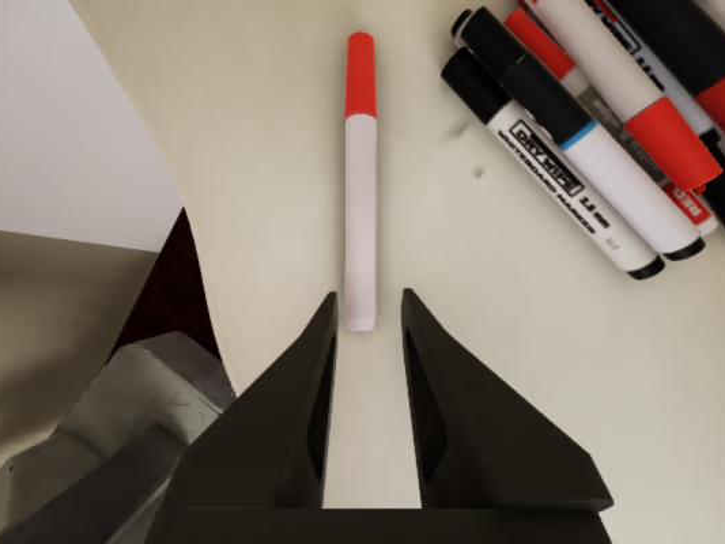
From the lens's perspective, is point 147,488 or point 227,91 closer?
point 227,91

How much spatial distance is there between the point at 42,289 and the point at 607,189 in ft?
3.352

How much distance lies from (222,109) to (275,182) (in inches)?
1.84

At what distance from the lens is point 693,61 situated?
12.2cm

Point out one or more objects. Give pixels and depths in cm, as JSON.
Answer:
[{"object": "black capped white marker", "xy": [589, 203], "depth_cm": 13.9}, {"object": "red capped marker", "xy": [355, 272], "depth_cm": 13.7}]

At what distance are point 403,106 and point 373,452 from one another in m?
0.175

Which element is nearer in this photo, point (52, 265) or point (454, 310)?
point (454, 310)

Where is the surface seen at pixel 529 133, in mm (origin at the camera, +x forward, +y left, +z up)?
(139, -77, 64)

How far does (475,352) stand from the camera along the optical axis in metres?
0.151

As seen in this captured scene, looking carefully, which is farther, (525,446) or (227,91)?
(227,91)

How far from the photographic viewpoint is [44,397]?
836 mm

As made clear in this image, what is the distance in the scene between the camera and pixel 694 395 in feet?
0.498

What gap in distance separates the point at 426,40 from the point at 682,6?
0.101m

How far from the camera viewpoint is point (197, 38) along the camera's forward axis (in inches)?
6.08

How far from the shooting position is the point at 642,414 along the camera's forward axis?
151mm

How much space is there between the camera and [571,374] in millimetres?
151

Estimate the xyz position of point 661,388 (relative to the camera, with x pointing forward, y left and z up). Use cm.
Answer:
(15.2, -15.0, -5.8)

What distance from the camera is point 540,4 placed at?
0.139 m
